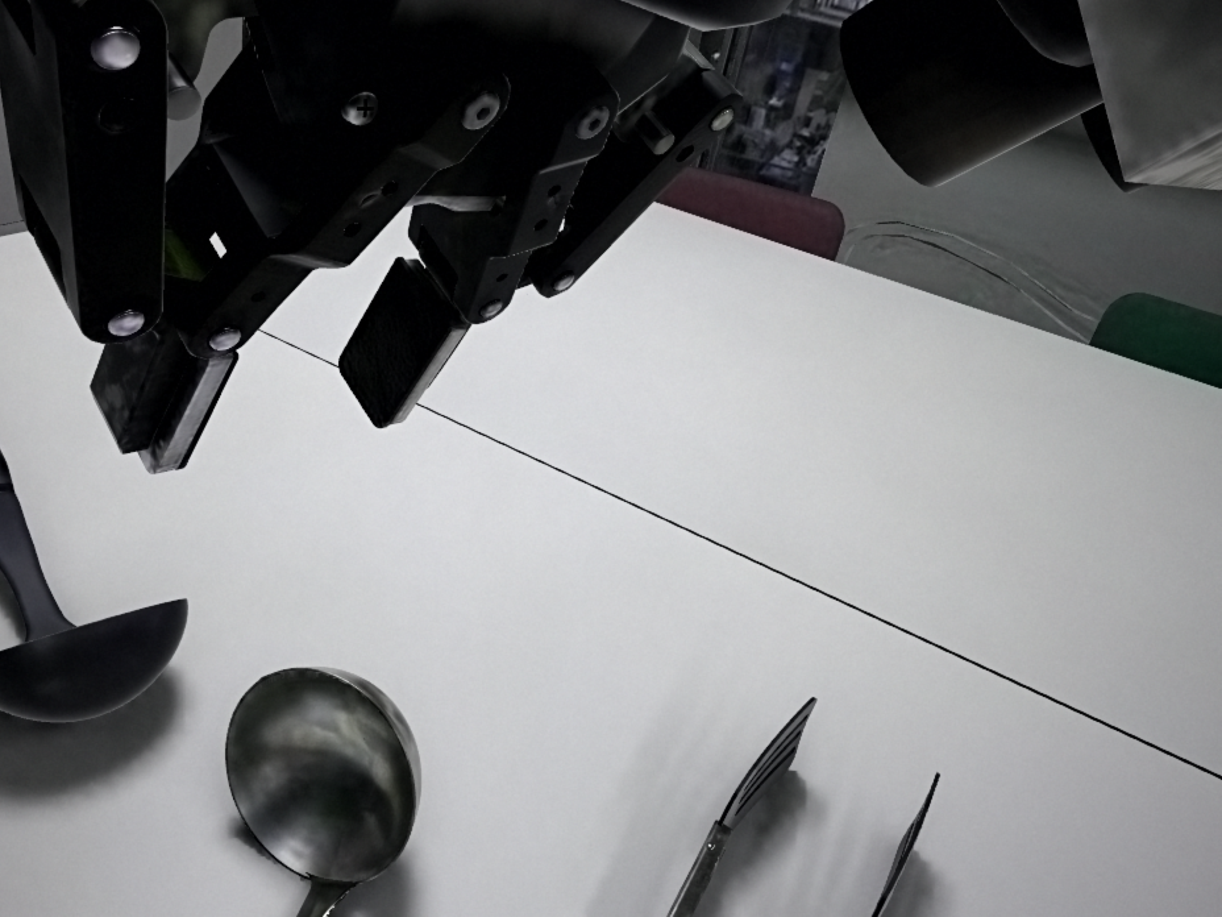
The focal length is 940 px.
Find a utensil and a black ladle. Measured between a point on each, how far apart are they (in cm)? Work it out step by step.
Utensil: pixel (345, 779), depth ~ 41.4 cm
Black ladle: pixel (73, 666), depth ~ 39.0 cm
Gap in the image plane ~ 12.1 cm
Depth gap = 41.4 - 39.0 = 2.4 cm
Straight-line distance = sqrt(gap in the image plane**2 + depth gap**2) = sqrt(12.1**2 + 2.4**2) = 12.3 cm
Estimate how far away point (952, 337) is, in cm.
110.7
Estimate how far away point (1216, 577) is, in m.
0.73
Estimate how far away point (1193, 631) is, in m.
0.66
